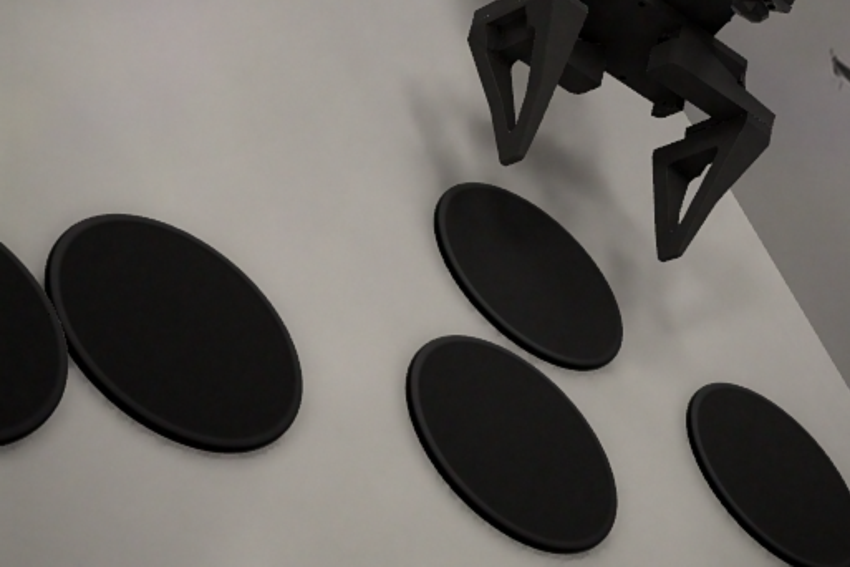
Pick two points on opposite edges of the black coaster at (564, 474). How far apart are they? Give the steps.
True size ≈ 11.2 cm
Edges: (417, 351), (604, 538)
Apparent size = √((604 − 417)² + (538 − 351)²) = 264 px
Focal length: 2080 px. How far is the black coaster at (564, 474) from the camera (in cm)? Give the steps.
Depth = focal length × true size ÷ apparent size = 2080 × 11.2 ÷ 264 = 88.2 cm
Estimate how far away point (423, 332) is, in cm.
90.3
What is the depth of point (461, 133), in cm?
104.3
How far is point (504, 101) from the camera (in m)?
0.97
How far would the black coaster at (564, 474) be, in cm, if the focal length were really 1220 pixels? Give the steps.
Depth = focal length × true size ÷ apparent size = 1220 × 11.2 ÷ 264 = 51.8 cm
